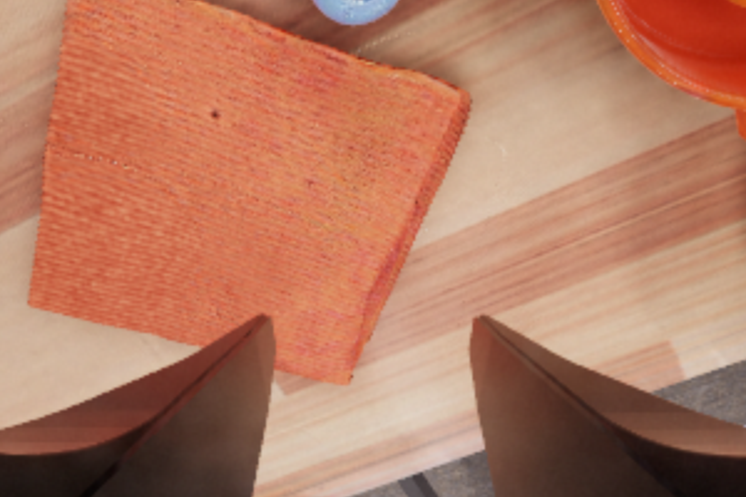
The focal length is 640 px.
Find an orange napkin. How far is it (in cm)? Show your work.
Location: (192, 120)
Edges: (47, 132), (412, 245)
Apparent size = √((412 − 47)² + (245 − 132)²) = 382 px
Real size ≈ 10.4 cm
Distance from the camera = focal length × real size ÷ apparent size = 640 × 10.4 ÷ 382 = 17.4 cm
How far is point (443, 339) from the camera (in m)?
0.199
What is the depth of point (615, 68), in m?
0.163
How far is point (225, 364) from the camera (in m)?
0.091
